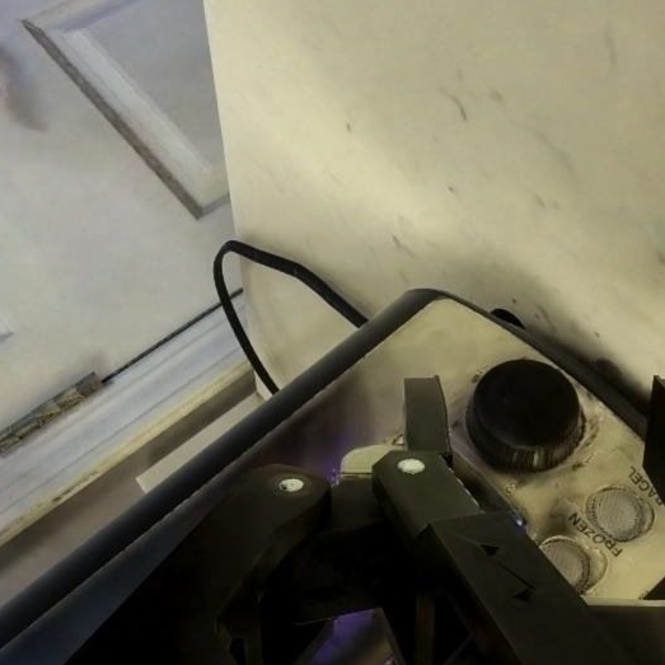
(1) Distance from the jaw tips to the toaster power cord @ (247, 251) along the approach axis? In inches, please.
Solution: I'd say 10 in.
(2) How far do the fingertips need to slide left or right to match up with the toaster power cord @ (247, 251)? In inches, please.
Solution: Probably 4 in to the left.
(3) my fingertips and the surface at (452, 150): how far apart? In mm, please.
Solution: Approximately 97 mm.
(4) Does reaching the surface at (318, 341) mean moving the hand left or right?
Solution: Left.
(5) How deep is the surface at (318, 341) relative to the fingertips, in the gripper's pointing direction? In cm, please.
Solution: Approx. 25 cm.
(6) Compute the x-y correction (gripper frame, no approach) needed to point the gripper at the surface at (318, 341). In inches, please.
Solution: Move 3 in to the left and 3 in down.
